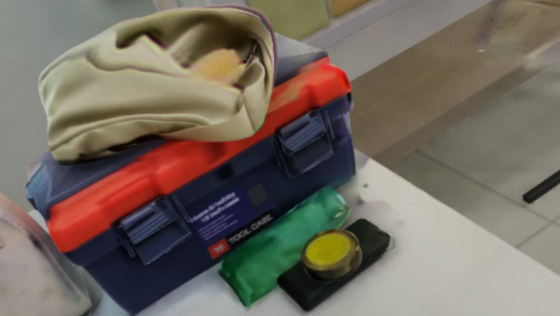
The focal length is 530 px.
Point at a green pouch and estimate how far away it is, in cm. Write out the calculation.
Location: (283, 242)
Opposite edges: (231, 287), (342, 198)
Size in pixels = √((342 - 231)² + (287 - 198)²) = 142 px
Real size ≈ 18.8 cm
Distance from the camera = focal length · real size / size in pixels = 530 · 18.8 / 142 = 70.2 cm
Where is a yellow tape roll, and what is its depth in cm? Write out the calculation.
Location: (328, 257)
Opposite edges: (302, 265), (359, 246)
Size in pixels = √((359 - 302)² + (265 - 246)²) = 60 px
Real size ≈ 7.0 cm
Distance from the camera = focal length · real size / size in pixels = 530 · 7.0 / 60 = 61.8 cm
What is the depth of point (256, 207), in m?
0.691
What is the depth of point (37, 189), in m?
0.613
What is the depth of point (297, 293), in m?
0.605
